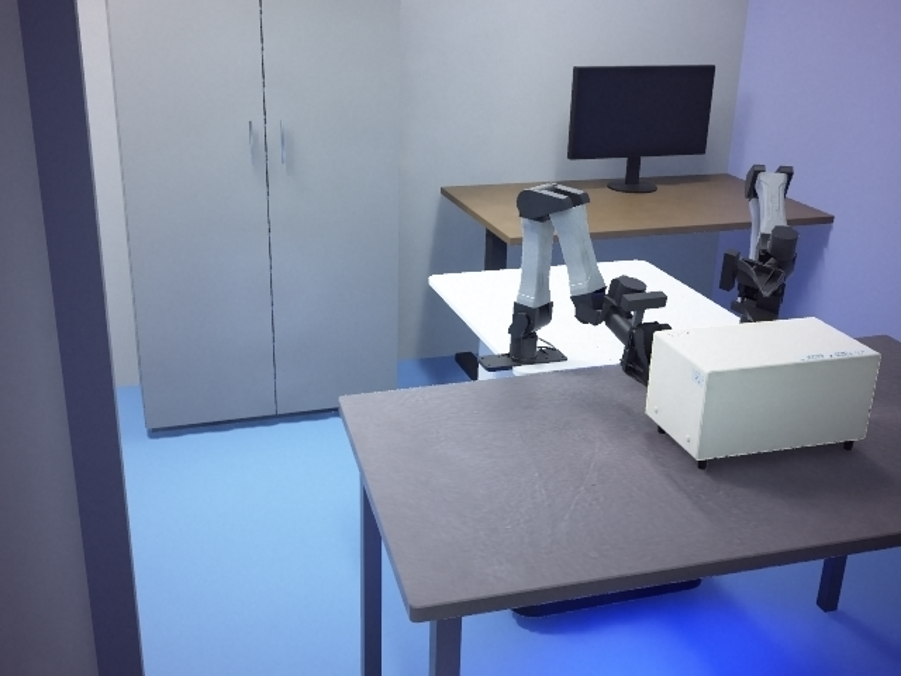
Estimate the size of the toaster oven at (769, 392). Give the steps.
Physical span ≈ 41.8 cm
Opposite edges: (646, 403), (875, 383)
Span in pixels = sqrt((875 - 646)^2 + (403 - 383)^2) = 230 px
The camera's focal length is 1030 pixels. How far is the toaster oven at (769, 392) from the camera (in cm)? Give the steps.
Distance = focal length * physical span / span in pixels = 1030 * 41.8 / 230 = 187.2 cm
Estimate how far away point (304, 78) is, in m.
3.289
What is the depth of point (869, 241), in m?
3.623
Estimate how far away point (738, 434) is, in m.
1.852
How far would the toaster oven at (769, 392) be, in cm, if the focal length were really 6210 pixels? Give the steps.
Distance = focal length * physical span / span in pixels = 6210 * 41.8 / 230 = 1128.6 cm
